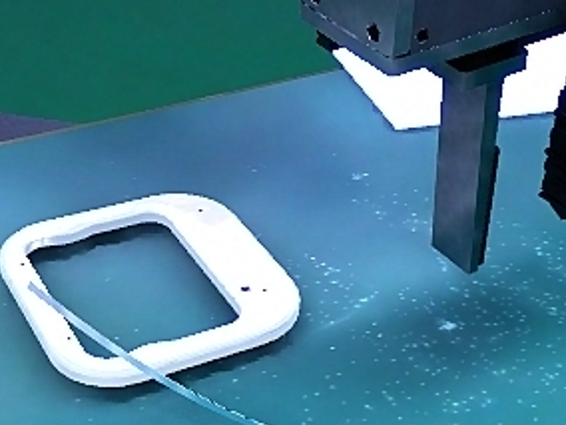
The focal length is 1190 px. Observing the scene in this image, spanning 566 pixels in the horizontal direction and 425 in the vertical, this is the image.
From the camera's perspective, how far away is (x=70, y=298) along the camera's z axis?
42.7 cm

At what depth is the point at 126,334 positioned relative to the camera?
41.3 centimetres

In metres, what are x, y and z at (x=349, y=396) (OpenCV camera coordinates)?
(0.022, 0.060, 0.393)

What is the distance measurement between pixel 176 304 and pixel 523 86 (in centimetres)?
24.3

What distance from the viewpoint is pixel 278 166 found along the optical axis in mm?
512

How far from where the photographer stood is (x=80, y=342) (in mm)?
408

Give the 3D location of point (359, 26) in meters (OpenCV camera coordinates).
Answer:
(0.021, -0.050, 0.317)

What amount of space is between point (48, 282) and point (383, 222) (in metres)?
0.14

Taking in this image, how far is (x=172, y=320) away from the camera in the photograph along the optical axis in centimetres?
42.1

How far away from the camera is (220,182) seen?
49.8cm

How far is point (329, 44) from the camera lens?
0.34 metres

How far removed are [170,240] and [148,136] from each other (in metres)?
0.08

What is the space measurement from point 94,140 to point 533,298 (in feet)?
0.66

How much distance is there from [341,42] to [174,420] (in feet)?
0.44

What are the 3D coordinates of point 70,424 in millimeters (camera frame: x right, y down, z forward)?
(-66, 66, 375)

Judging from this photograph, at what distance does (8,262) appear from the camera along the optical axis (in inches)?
16.73

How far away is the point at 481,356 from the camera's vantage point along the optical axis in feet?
1.36
